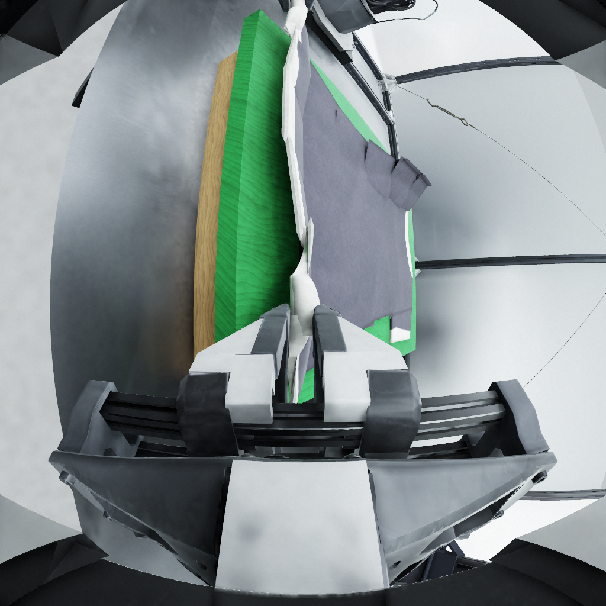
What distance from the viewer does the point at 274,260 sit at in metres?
0.221

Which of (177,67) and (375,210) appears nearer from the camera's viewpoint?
(177,67)

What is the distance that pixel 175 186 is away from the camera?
0.226 meters

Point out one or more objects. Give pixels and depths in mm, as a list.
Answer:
- garment (340, 241): 302 mm

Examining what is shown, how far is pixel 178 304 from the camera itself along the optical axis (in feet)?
0.759

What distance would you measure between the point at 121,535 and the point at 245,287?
21.9 centimetres

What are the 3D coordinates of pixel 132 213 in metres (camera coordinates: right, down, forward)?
(-0.123, -0.065, 0.195)

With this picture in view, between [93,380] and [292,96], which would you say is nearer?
[93,380]

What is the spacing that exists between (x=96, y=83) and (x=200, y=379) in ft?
0.763

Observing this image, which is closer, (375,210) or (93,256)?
(93,256)

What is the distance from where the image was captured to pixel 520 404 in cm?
7.7

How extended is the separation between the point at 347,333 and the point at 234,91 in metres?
0.214

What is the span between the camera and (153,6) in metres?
0.172

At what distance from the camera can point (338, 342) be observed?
0.327ft

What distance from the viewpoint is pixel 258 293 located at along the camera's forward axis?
20.6 cm

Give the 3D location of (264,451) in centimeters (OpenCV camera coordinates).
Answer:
(-1.3, 4.9, 9.4)

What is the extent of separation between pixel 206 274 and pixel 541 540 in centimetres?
24.5

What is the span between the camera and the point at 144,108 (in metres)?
0.192
